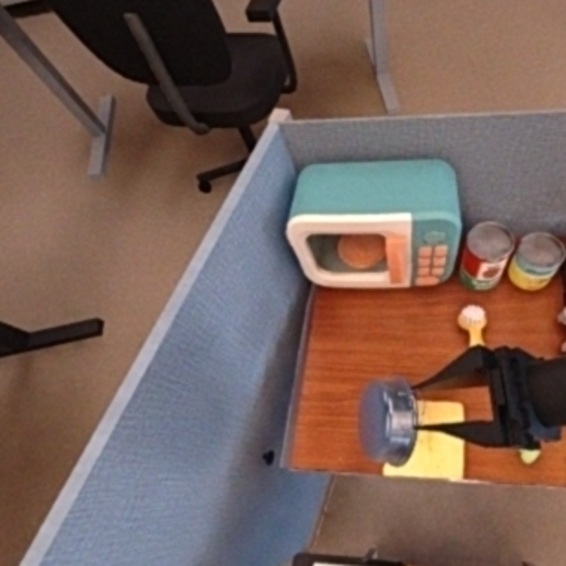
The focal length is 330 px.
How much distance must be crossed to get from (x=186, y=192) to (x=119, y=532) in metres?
1.82

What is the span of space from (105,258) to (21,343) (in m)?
0.49

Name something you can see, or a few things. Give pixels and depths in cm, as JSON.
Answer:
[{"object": "silver pot", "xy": [379, 405], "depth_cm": 30.1}]

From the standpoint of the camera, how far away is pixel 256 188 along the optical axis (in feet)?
1.54

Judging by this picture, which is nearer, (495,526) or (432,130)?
(432,130)

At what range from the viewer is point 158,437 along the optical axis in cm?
37.6

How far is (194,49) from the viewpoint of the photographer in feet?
4.02

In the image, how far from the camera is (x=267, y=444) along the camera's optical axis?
590 mm

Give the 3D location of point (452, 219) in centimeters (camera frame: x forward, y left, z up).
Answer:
(39.1, -21.3, 7.7)

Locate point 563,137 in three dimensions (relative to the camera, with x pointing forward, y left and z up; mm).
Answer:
(372, -349, 181)

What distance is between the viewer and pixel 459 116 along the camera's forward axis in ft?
1.31

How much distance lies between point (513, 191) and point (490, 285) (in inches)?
5.41

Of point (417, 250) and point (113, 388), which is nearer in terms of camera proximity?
point (417, 250)

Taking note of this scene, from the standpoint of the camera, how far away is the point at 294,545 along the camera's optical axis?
2.670 ft

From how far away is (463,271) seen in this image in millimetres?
472

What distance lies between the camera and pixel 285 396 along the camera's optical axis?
0.62m

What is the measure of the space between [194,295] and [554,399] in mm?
357
